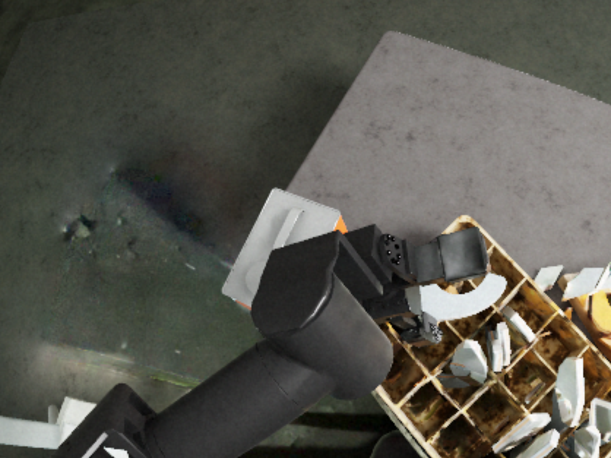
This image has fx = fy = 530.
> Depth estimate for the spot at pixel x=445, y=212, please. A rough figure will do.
1.0 meters
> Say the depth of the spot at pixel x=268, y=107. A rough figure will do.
1.5 meters
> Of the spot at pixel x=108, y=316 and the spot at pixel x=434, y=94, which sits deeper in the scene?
the spot at pixel x=108, y=316
